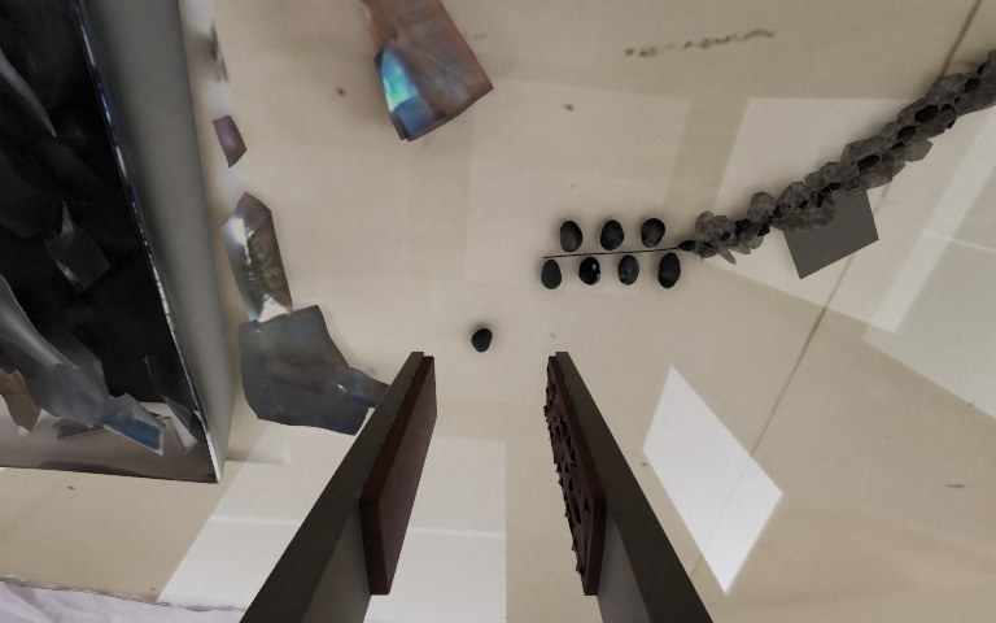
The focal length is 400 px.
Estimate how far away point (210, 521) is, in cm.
33.5
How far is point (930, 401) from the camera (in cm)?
28.4
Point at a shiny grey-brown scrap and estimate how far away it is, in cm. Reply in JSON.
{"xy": [248, 268], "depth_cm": 23.1}
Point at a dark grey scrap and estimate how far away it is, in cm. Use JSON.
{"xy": [292, 375], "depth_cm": 25.7}
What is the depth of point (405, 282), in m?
0.242
